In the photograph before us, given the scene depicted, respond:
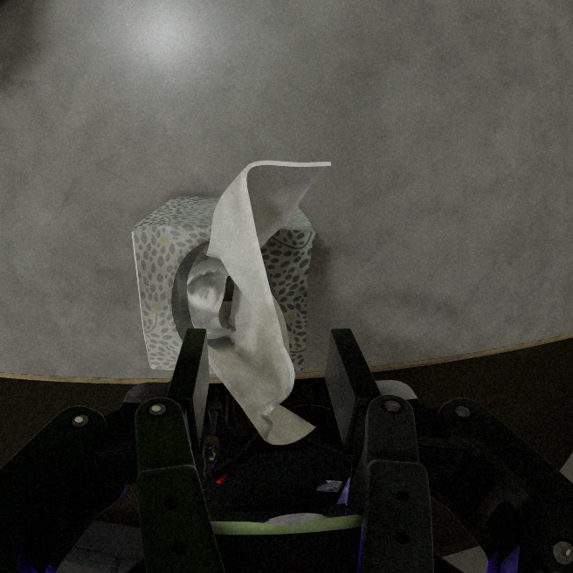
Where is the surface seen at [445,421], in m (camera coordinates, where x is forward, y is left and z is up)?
(0.078, -0.040, -0.033)

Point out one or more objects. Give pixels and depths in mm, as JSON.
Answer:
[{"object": "white tissue", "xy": [251, 227], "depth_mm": 106}]

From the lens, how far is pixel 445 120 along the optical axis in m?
0.313

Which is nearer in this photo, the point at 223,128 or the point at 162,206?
the point at 162,206

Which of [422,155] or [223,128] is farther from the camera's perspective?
[422,155]

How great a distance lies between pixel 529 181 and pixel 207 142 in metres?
0.367

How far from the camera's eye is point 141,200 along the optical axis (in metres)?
0.317

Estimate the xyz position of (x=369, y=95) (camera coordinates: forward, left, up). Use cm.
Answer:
(29.9, -8.2, 17.8)

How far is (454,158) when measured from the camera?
330 mm

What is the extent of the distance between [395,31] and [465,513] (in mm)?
368

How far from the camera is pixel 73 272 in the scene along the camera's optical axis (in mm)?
338

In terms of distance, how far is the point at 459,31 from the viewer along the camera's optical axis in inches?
10.78

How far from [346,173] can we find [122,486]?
1.031 feet

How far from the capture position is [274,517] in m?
0.477

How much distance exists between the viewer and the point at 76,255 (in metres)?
0.331

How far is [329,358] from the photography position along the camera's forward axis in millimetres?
124

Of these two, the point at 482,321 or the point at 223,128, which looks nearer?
the point at 223,128

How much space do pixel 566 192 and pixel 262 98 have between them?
396 millimetres
